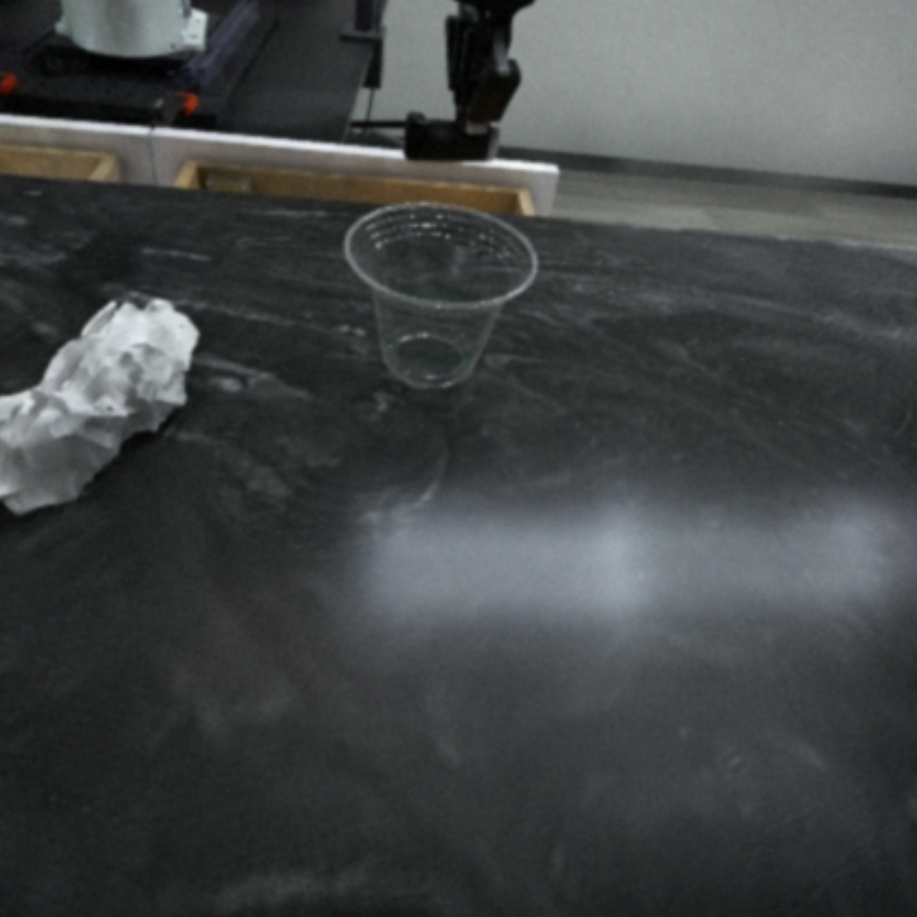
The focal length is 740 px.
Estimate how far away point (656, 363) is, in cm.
45.9
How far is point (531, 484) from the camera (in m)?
0.372
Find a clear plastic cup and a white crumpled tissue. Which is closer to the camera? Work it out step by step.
Clear plastic cup: at (414, 291), depth ≈ 43.7 cm
White crumpled tissue: at (128, 350), depth ≈ 33.9 cm
Compare the depths: 33.9 < 43.7
Answer: white crumpled tissue
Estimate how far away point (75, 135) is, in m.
0.717
